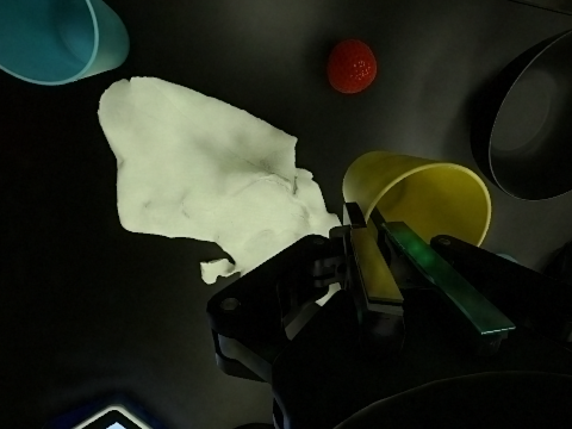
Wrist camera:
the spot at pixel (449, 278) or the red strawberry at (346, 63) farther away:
the red strawberry at (346, 63)
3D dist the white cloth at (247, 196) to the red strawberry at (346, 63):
0.161 metres
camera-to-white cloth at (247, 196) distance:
0.309 metres
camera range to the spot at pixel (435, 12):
0.274 metres
